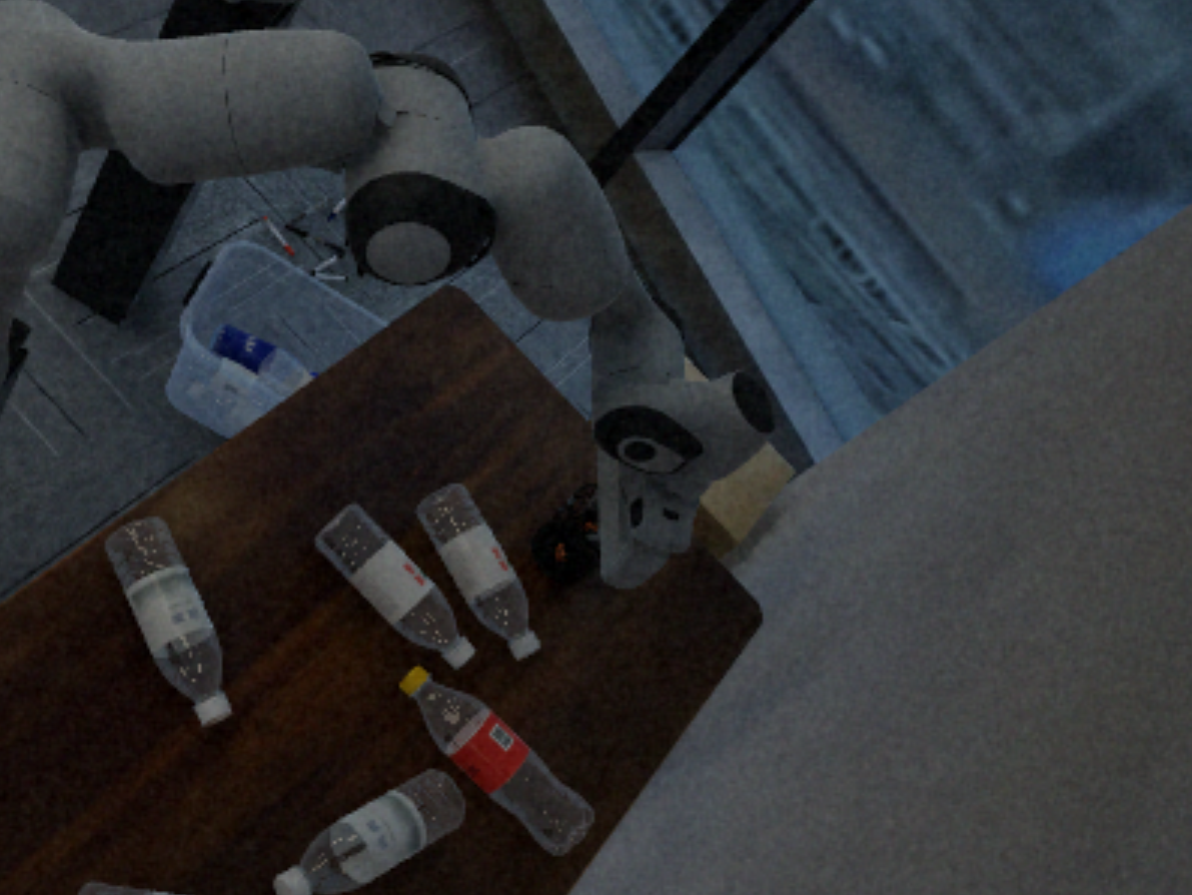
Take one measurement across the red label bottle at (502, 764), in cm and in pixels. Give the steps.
Actual span: about 22.6 cm
Endpoints: (420, 686), (581, 840)
Span in pixels = sqrt((581 - 420)^2 + (840 - 686)^2) = 223 px
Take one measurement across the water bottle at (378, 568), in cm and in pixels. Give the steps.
Actual span: about 19.0 cm
Endpoints: (331, 519), (454, 648)
Span in pixels = sqrt((454 - 331)^2 + (648 - 519)^2) = 178 px
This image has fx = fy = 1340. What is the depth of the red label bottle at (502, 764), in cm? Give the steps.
Depth = focal length * actual span / span in pixels = 1340 * 22.6 / 223 = 135.8 cm
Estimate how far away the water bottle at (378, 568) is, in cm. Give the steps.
Depth = focal length * actual span / span in pixels = 1340 * 19.0 / 178 = 143.0 cm
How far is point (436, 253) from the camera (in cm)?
105.1
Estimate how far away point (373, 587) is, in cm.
142.1
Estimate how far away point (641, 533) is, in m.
1.406
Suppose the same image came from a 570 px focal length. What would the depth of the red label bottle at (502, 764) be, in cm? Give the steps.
Depth = focal length * actual span / span in pixels = 570 * 22.6 / 223 = 57.8 cm
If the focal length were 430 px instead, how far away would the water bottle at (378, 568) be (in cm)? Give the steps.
Depth = focal length * actual span / span in pixels = 430 * 19.0 / 178 = 45.9 cm
